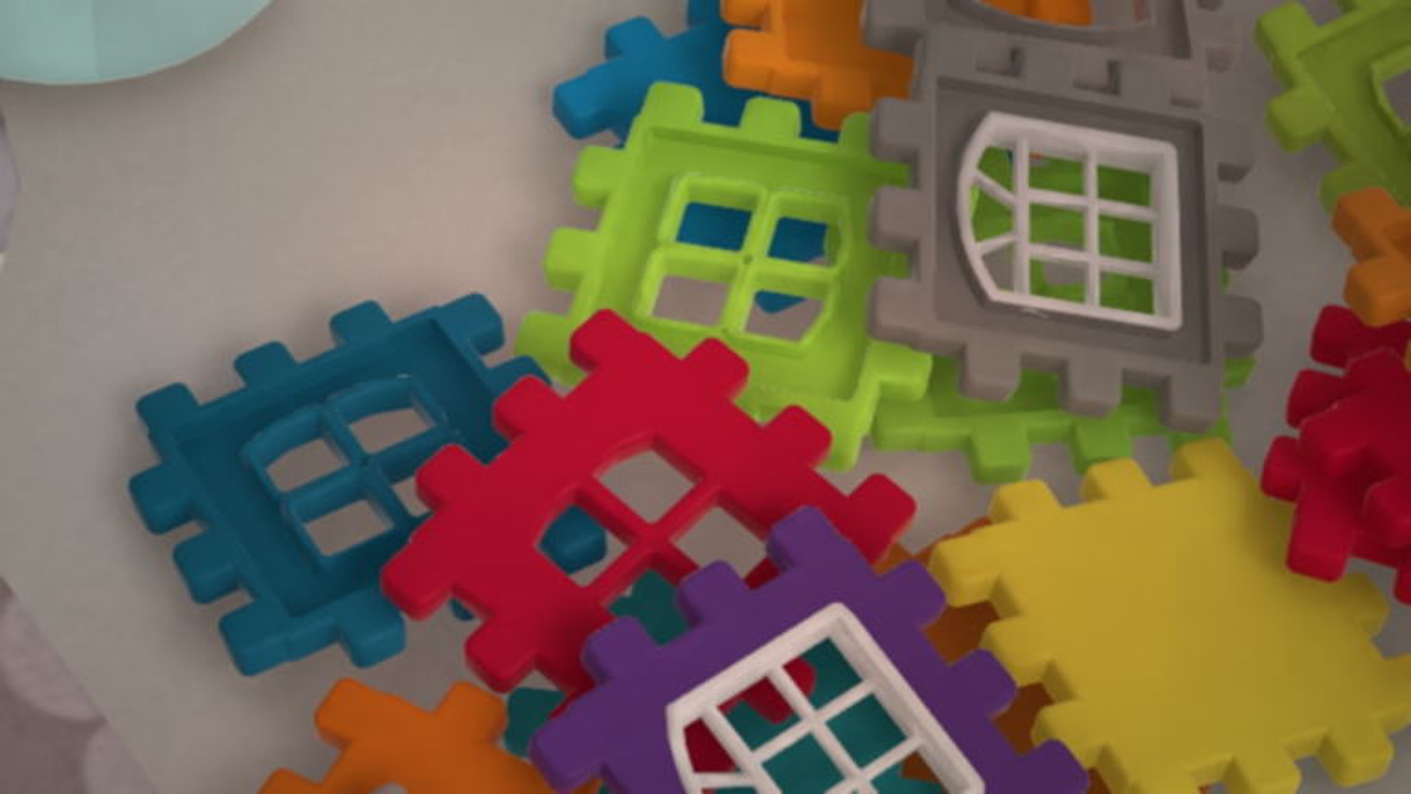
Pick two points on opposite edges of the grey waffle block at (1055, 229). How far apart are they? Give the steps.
Real size ≈ 5.6 cm
Edges: (869, 200), (1252, 261)
Apparent size = √((1252 - 869)² + (261 - 200)²) = 388 px
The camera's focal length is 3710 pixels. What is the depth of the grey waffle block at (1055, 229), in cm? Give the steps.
Depth = focal length × real size / apparent size = 3710 × 5.6 / 388 = 53.5 cm
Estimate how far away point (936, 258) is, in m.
0.502
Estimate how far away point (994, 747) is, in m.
0.451
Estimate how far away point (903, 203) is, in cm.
50.1
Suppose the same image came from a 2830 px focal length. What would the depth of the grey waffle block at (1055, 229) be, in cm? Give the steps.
Depth = focal length × real size / apparent size = 2830 × 5.6 / 388 = 40.8 cm
